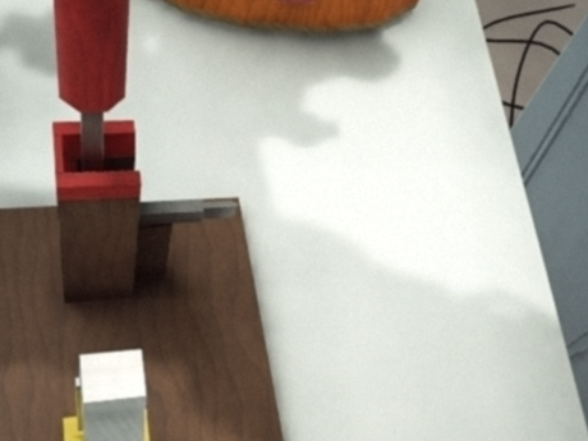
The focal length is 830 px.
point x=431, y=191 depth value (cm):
36.6
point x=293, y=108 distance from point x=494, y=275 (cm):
11.5
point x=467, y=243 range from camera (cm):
35.4
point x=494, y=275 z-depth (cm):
34.8
